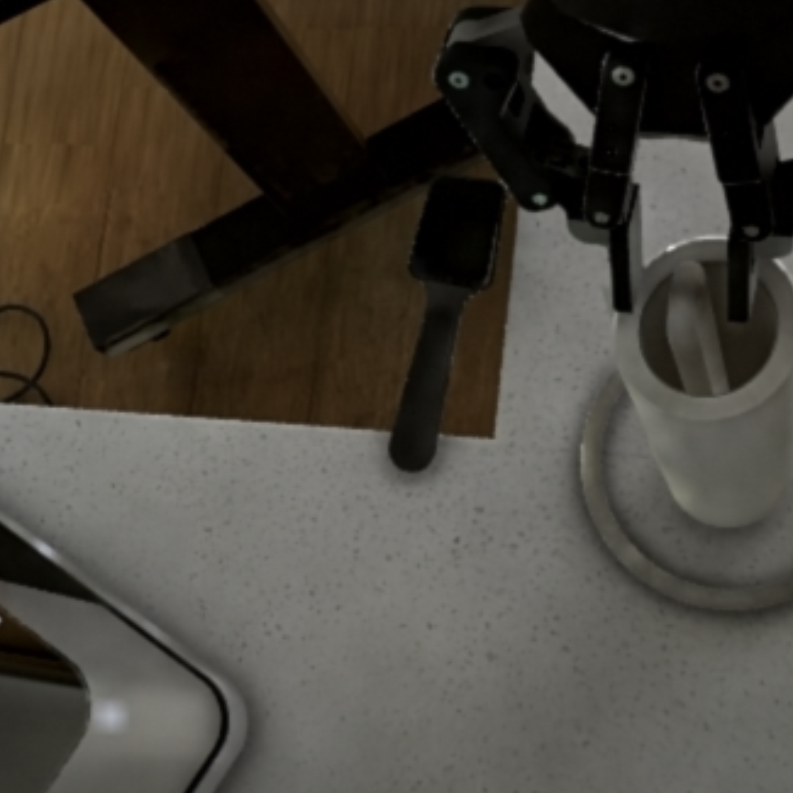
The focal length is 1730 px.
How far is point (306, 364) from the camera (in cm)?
187.8
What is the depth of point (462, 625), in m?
0.845
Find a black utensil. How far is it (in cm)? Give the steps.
Pixel: (462, 250)
Edges: (419, 470), (466, 176)
Apparent span = √((466 − 419)² + (470 − 176)²) = 298 px
Real span ≈ 14.9 cm
Depth = focal length × real span ÷ apparent span = 1730 × 14.9 ÷ 298 = 86.5 cm
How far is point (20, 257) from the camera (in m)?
2.000
